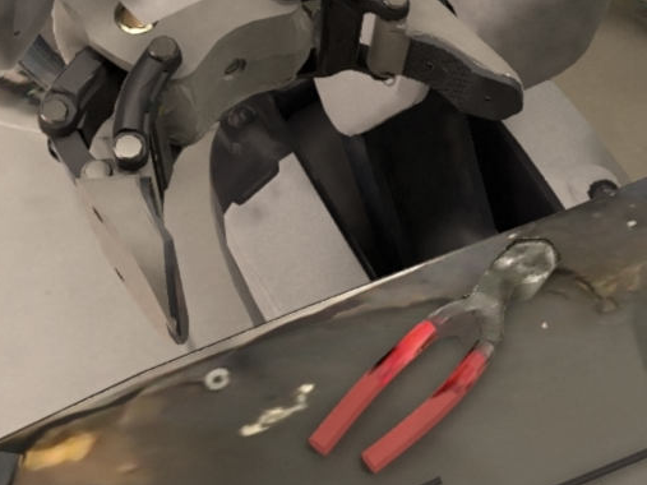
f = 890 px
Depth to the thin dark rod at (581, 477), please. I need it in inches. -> 18.5 inches
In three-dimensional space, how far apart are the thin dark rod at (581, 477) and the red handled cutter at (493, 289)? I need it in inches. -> 5.0 inches
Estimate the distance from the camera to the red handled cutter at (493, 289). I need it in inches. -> 21.3 inches
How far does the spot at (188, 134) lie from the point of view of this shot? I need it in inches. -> 11.2 inches
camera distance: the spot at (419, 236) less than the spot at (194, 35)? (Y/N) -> N
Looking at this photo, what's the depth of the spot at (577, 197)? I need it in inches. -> 51.5 inches
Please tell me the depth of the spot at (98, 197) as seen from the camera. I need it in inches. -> 9.1 inches
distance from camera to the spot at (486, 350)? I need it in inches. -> 20.2 inches
